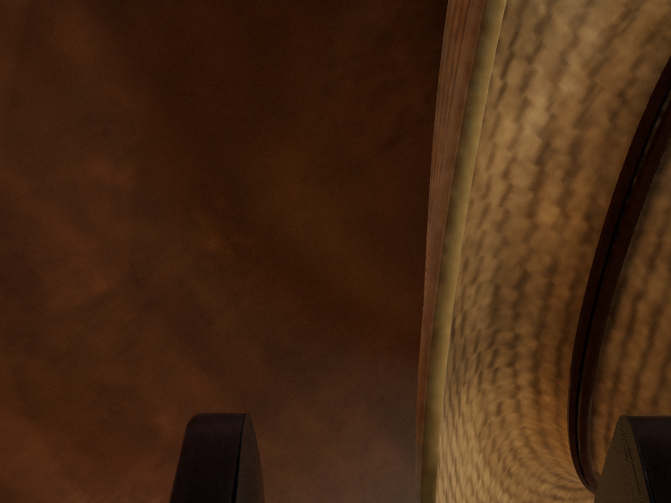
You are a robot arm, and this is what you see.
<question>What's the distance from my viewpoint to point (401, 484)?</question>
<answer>about 25.4 cm</answer>
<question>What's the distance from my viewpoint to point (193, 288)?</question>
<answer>about 16.9 cm</answer>
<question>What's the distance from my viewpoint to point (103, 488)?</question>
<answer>about 19.3 cm</answer>
